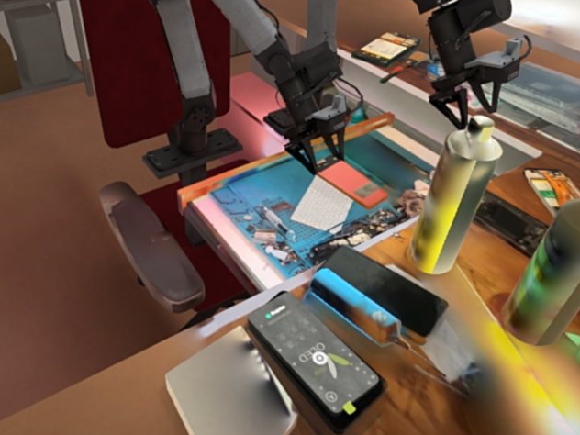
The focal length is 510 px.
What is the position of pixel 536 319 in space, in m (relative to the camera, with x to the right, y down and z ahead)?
(0.294, 0.123, 0.652)

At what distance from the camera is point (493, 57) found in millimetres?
888

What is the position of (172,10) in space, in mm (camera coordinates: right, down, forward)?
(-206, -362, 861)

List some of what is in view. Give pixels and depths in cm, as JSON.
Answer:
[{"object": "translucent plastic packet", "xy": [570, 122], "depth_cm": 108.6}, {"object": "yellow spray can", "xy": [473, 168], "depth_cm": 63.3}, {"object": "black phone", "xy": [372, 397], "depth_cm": 59.1}, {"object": "replacement screen", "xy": [342, 384], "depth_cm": 59.0}, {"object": "salmon-red phone panel", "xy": [345, 184], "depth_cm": 100.4}]

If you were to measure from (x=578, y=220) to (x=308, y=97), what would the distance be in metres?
0.56

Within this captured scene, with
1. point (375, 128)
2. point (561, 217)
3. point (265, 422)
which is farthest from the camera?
point (375, 128)

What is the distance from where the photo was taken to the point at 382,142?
119.8 centimetres

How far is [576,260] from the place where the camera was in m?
0.58

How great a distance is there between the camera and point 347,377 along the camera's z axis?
597mm

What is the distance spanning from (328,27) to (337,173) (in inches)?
12.68

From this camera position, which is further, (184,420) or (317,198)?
(317,198)

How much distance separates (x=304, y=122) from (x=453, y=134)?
39.9cm

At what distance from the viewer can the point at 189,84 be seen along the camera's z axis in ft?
3.15

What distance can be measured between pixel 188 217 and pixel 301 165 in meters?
0.28

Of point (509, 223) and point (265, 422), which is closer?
point (265, 422)

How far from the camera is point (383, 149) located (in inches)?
46.39

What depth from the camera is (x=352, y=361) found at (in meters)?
0.61

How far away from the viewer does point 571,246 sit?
1.899 ft
